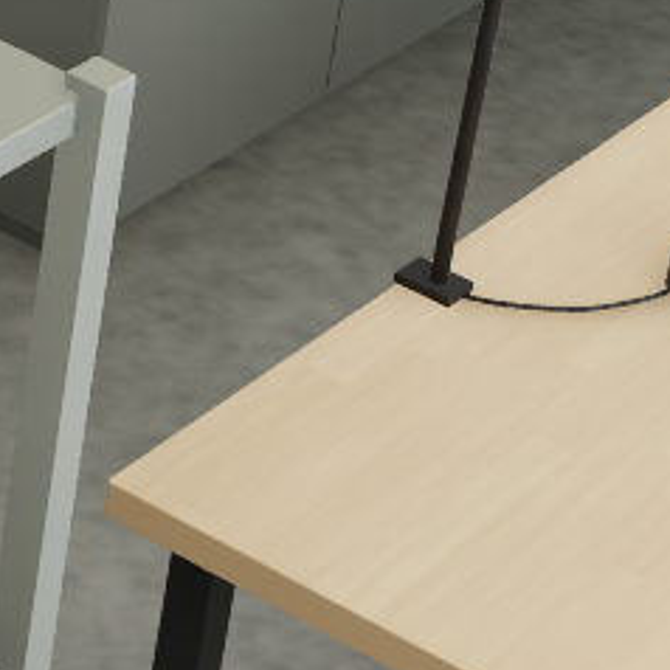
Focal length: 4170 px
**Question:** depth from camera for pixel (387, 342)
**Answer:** 4.17 meters.

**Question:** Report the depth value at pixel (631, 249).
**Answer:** 4.40 meters.

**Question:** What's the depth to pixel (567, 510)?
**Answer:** 3.97 meters.

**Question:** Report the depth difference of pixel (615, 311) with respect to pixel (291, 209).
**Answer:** -1.53 meters.

